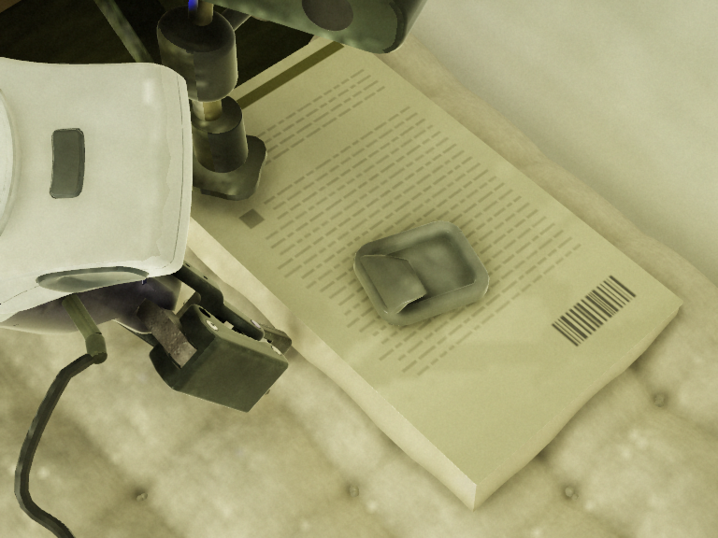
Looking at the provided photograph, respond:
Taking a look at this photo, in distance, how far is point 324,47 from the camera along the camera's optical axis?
643mm

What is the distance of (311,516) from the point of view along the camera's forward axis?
546 mm

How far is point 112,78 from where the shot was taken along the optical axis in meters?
0.390

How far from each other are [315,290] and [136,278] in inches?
6.59

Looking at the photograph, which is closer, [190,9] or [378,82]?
[190,9]

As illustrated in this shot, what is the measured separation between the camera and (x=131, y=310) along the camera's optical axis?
0.475 m

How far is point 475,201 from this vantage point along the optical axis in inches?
23.28

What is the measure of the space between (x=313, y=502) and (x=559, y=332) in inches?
5.05

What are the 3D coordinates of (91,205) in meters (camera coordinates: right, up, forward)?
(-0.080, 0.019, 0.382)

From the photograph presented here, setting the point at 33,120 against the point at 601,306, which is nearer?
the point at 33,120

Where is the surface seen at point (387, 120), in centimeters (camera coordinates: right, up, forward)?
(1.4, 7.1, 61.7)

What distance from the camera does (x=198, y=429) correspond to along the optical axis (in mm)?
565

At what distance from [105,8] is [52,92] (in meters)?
0.216

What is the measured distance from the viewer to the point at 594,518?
0.539 meters

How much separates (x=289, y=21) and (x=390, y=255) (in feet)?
0.471

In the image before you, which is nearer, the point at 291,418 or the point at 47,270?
the point at 47,270

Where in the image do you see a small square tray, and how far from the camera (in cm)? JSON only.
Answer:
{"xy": [390, 280], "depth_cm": 54.1}

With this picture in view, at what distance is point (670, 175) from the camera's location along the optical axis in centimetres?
61.1
